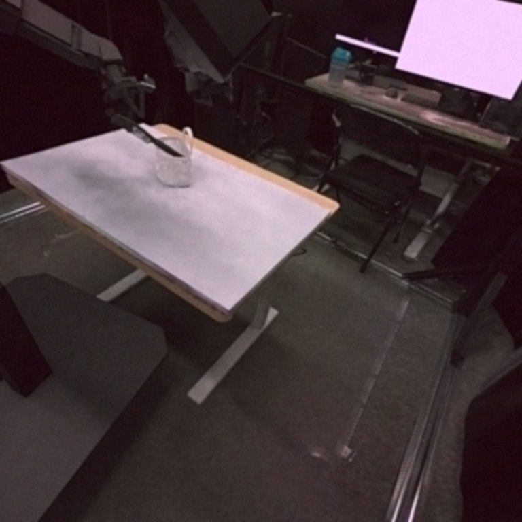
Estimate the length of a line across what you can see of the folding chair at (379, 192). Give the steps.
Real span ≈ 46.1 cm
Opposite edges: (320, 180), (414, 200)
Span in pixels = √((414 - 320)² + (200 - 180)²) = 96 px
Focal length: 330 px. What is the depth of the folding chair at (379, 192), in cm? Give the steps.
Distance = focal length · real span / span in pixels = 330 · 46.1 / 96 = 158.5 cm
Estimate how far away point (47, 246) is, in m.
1.59
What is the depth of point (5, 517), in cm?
67.8
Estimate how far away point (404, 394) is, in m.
1.28
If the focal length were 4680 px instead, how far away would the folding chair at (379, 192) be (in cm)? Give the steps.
Distance = focal length · real span / span in pixels = 4680 · 46.1 / 96 = 2247.4 cm
